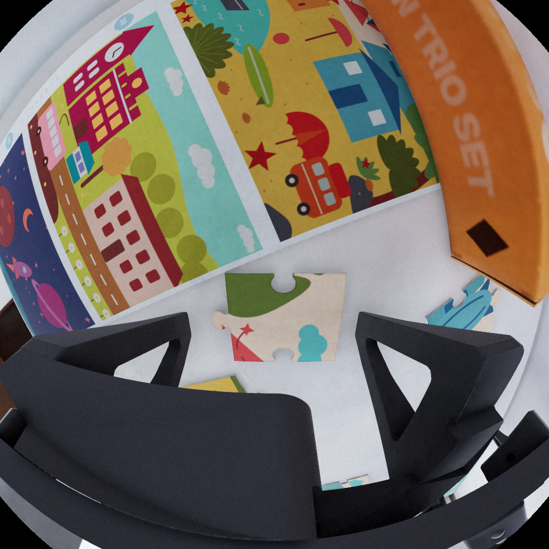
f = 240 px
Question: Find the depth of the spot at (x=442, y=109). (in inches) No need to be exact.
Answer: around 3 inches

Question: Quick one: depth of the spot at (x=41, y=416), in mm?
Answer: around 24 millimetres

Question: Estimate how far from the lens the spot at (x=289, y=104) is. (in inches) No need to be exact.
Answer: around 3 inches

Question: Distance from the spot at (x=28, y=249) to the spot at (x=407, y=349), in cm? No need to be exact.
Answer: around 23 centimetres

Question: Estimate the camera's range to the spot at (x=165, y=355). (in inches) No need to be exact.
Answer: around 4 inches

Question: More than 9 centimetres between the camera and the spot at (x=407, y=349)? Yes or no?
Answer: no

